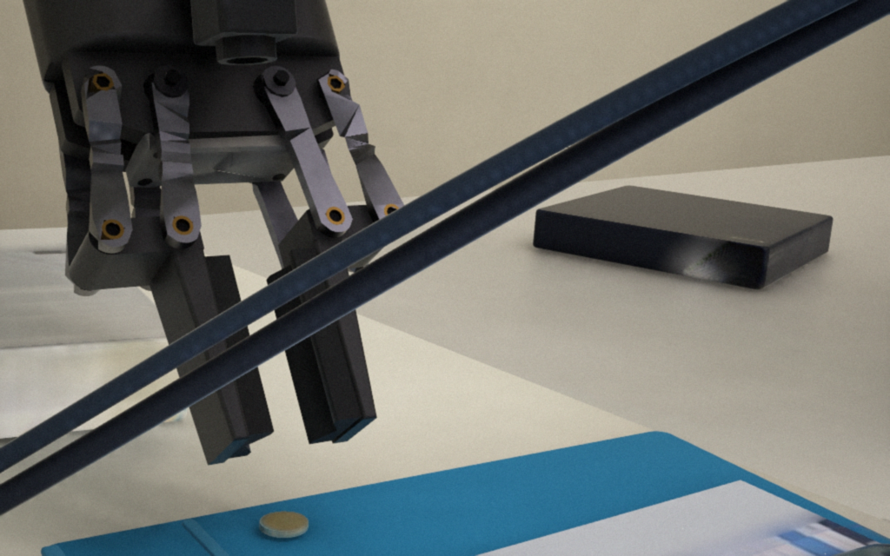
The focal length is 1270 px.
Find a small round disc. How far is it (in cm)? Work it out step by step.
Position in the image: (275, 521)
Edge pixels: (259, 524), (308, 524)
Size in the image = 308 - 259 = 49 px
True size ≈ 1.4 cm
Depth = focal length · true size / size in the image = 1270 · 1.4 / 49 = 36.3 cm
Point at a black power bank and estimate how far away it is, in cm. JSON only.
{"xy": [715, 244], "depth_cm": 73.1}
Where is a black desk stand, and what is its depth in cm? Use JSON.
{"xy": [600, 137], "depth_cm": 22.6}
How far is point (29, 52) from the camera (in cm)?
114.8
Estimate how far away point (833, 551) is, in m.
0.375
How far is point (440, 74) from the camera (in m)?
1.470
